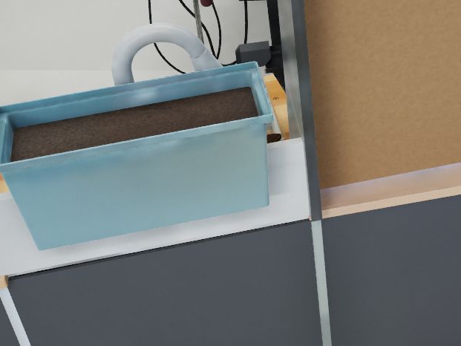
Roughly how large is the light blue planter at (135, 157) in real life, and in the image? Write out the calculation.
True size ≈ 24.0 cm
Opposite edges: (4, 181), (266, 134)
Size in the image = √((266 - 4)² + (181 - 134)²) = 266 px
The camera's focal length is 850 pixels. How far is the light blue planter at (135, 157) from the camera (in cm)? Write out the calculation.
Depth = focal length · true size / size in the image = 850 · 24.0 / 266 = 76.7 cm
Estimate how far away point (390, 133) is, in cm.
91.7
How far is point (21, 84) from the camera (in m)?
2.266
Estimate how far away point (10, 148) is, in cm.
81.2
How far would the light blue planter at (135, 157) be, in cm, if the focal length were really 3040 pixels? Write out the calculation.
Depth = focal length · true size / size in the image = 3040 · 24.0 / 266 = 274.3 cm
